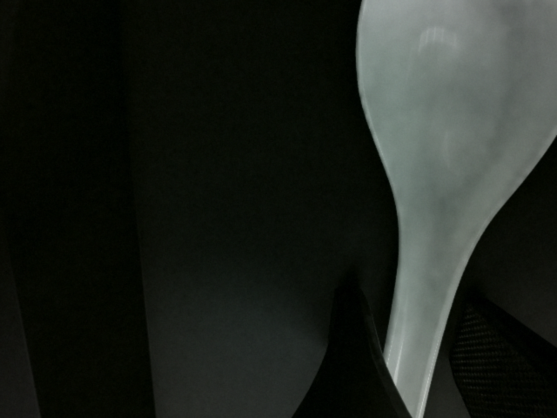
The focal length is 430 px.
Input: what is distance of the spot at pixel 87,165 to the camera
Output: 9.8 centimetres.
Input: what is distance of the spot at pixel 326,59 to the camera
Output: 10.0 centimetres.
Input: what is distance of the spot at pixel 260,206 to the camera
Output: 11.1 centimetres.
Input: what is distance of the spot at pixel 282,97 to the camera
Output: 10.3 centimetres.
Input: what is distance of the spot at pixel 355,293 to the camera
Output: 11.2 centimetres.
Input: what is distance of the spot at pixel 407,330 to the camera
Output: 11.3 centimetres.
